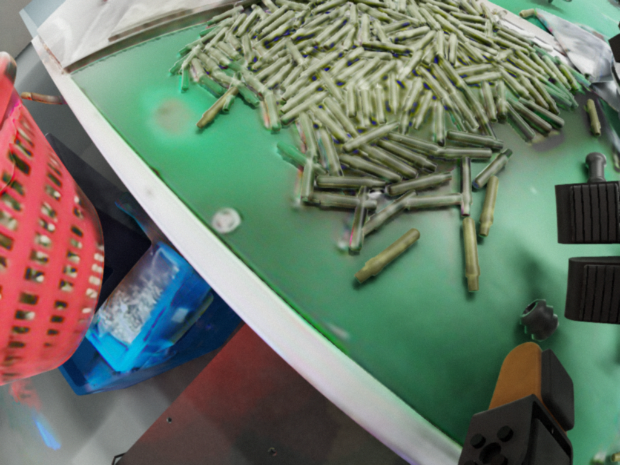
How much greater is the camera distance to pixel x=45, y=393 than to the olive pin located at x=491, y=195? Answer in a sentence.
It's 690 mm farther away.
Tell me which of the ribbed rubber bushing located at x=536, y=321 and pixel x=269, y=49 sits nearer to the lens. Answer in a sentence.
The ribbed rubber bushing located at x=536, y=321 is nearer the lens.
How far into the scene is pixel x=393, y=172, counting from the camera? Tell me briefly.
Approximately 143 mm.
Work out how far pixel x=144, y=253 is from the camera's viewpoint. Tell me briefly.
Looks like 711 mm.
